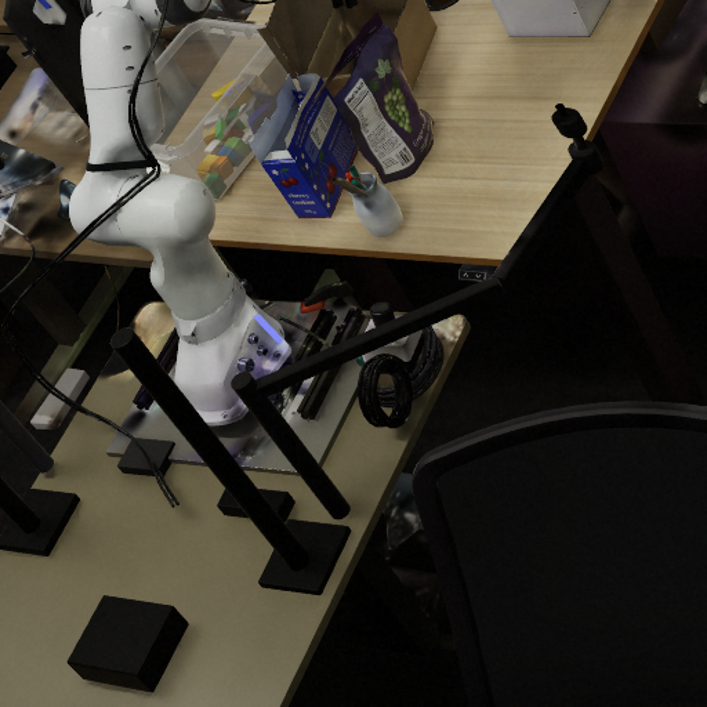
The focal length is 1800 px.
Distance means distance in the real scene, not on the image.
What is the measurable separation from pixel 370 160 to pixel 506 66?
1.031ft

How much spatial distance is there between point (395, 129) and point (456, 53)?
0.942ft

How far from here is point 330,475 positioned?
2.73 metres

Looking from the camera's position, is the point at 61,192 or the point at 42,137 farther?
the point at 42,137

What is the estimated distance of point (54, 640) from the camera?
275.9 centimetres

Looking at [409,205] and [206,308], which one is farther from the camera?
[409,205]

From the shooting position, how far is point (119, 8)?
8.607ft

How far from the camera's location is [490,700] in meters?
2.47

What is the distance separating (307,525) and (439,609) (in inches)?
36.25

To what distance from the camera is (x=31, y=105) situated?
3916mm

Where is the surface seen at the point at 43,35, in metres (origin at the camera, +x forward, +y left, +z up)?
(3.325, 0.574, 0.589)

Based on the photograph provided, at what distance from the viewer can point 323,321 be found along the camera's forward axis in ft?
9.59

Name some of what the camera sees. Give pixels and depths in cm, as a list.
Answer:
- white jar (384, 218): 290.8 cm
- purple snack bag (385, 122): 296.1 cm

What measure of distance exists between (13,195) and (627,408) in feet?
6.18

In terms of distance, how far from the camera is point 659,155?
3600mm

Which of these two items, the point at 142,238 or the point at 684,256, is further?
the point at 684,256

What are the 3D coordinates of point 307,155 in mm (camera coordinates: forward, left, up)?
(2985, 77, 329)

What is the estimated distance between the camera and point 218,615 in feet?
8.66
